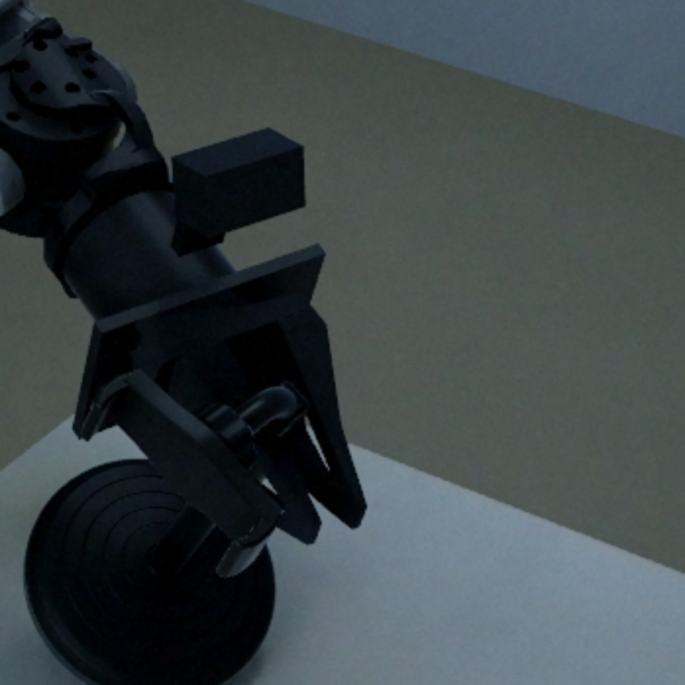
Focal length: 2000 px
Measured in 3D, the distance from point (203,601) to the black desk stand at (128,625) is 0.035 m.
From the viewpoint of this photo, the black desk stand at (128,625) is 0.855 m away.
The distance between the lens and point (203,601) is 0.871 m.
